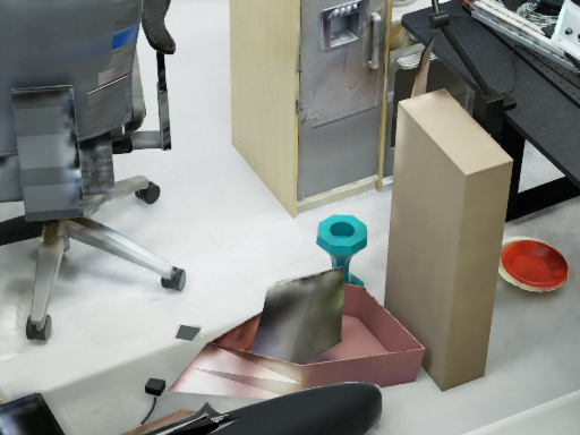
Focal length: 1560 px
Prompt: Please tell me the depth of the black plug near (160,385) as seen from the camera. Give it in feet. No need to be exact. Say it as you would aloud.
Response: thirteen feet

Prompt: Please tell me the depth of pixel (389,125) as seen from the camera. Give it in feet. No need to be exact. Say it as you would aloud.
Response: fourteen feet

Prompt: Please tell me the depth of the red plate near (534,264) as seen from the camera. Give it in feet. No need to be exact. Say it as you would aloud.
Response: fourteen feet

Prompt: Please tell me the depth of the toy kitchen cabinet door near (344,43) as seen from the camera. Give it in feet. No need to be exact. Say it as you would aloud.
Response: thirteen feet

